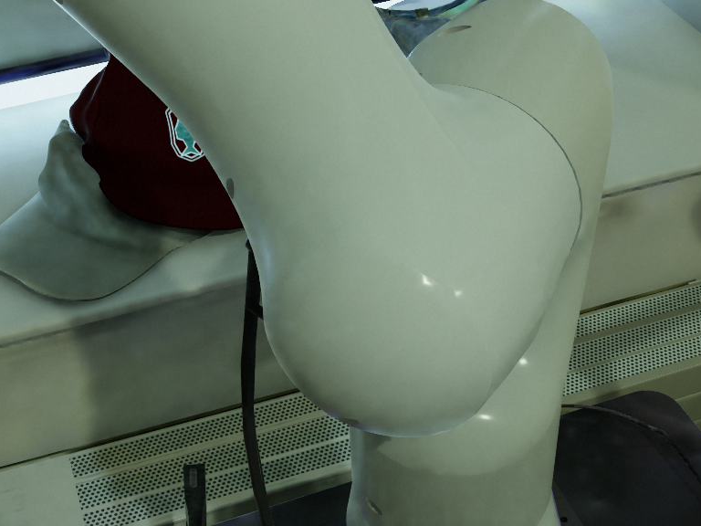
The spot at pixel (163, 109) to the spot at pixel (629, 352), how far in millimetres? Answer in a sentence.
Answer: The distance is about 545 mm.
the spot at pixel (526, 355) vs the spot at pixel (93, 362), which is further away
Answer in a sentence.
Answer: I think the spot at pixel (93, 362).
Is the spot at pixel (613, 182) less than 600 mm from the camera? Reply YES or NO.
Answer: NO.
Distance from the spot at pixel (260, 312) to the spot at pixel (526, 355) in millimetres? Answer in a sentence.
Answer: I'd say 137 mm.
